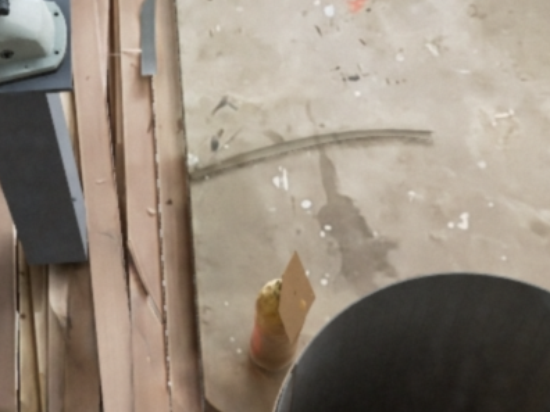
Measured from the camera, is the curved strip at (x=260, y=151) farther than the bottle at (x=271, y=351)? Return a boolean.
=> true
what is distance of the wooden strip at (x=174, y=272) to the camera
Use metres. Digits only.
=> 2.59
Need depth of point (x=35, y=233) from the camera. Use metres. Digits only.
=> 2.48
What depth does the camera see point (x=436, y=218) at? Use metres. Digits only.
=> 2.62
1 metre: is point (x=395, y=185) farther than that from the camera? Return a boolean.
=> true
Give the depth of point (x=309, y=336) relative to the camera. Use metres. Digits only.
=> 2.47
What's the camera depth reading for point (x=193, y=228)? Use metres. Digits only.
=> 2.59
